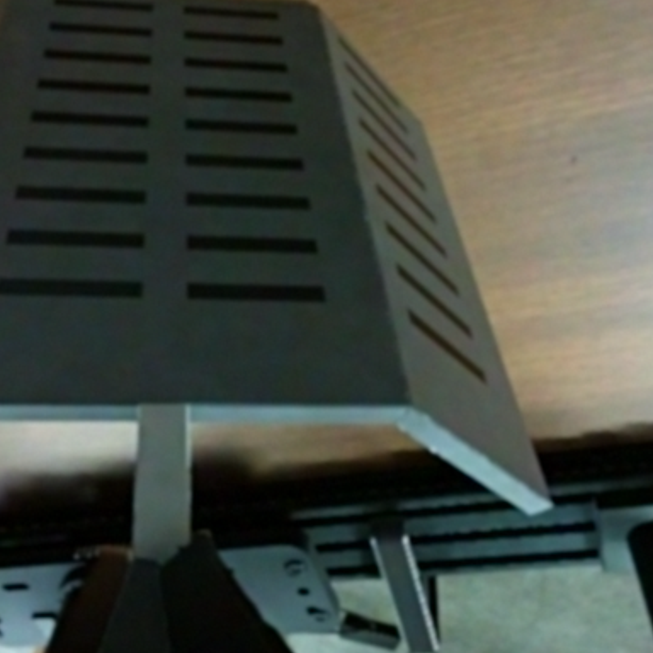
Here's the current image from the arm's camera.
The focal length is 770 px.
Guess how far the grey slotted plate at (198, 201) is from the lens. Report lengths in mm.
114 mm
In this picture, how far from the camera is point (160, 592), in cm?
6.7 cm
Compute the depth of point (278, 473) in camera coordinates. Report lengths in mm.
367 mm
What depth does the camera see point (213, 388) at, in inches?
3.7 in
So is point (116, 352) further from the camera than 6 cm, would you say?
Yes
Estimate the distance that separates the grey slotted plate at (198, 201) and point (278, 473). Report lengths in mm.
268 mm
